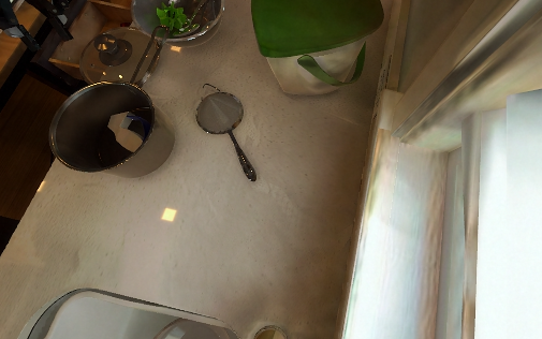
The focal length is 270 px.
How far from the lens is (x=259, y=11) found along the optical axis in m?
0.40

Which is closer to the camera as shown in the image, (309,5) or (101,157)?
(309,5)

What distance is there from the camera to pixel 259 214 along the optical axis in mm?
559

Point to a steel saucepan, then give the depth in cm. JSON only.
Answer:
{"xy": [84, 149], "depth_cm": 58.9}

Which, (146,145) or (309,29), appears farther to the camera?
(146,145)

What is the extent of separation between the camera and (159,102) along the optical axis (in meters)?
0.64

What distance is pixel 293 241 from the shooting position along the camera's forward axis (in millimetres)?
539

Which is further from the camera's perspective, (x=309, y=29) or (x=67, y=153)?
(x=67, y=153)

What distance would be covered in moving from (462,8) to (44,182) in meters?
0.78

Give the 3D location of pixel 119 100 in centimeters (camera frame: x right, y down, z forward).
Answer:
(-29.2, -14.9, 59.5)

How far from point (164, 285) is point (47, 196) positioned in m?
0.30

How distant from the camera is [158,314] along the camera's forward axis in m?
0.77

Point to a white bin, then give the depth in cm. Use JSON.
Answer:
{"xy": [318, 43], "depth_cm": 36.8}

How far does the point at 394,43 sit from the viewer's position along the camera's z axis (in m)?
0.48

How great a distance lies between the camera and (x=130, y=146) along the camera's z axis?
21.54 inches

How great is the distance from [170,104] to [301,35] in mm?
368

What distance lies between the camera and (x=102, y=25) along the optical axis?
3.540ft

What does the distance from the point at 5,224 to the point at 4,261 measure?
129.9 cm

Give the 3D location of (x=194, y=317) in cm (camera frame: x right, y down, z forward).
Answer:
(-12.6, 26.6, 56.9)
